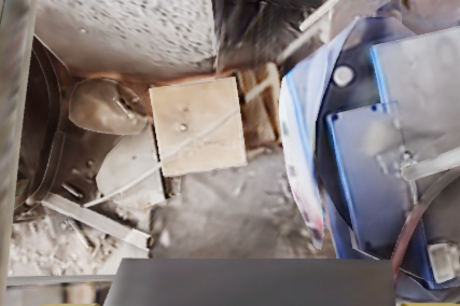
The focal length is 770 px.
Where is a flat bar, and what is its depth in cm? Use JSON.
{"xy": [80, 216], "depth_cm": 105.6}
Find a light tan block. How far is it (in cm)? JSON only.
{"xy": [187, 127], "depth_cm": 100.8}
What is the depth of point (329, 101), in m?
0.638
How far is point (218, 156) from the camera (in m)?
1.017
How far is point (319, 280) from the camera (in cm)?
8.6
